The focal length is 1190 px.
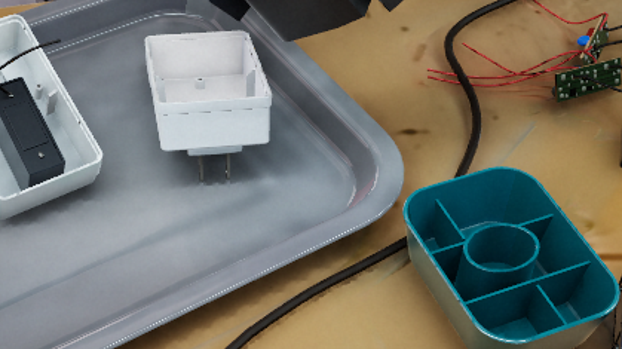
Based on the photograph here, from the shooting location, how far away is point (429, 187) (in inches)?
20.75

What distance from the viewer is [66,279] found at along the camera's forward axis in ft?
1.69

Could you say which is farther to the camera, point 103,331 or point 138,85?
point 138,85

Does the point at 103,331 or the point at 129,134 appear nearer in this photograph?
the point at 103,331

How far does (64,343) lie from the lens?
492 millimetres

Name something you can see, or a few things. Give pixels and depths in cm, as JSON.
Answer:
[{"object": "black battery", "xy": [21, 149], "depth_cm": 52.3}, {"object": "open white box", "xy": [210, 69], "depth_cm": 60.9}, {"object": "teal container", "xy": [484, 262], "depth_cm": 53.6}]

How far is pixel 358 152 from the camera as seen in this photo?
0.57 meters

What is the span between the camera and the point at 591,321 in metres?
0.48

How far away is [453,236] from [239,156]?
4.51 inches

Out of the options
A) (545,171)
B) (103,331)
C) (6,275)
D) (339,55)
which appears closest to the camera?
(103,331)

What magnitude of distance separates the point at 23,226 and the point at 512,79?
26.5 centimetres

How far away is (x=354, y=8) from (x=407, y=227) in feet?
0.32

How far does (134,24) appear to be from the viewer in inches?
25.19

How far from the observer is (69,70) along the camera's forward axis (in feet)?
2.01

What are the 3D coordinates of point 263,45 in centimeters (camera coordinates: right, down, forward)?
(-2.4, -6.7, 61.6)

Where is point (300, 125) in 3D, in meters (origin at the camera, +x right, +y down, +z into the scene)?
(-0.005, -0.024, 0.594)

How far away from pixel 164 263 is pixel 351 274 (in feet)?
0.27

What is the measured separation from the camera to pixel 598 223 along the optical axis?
563mm
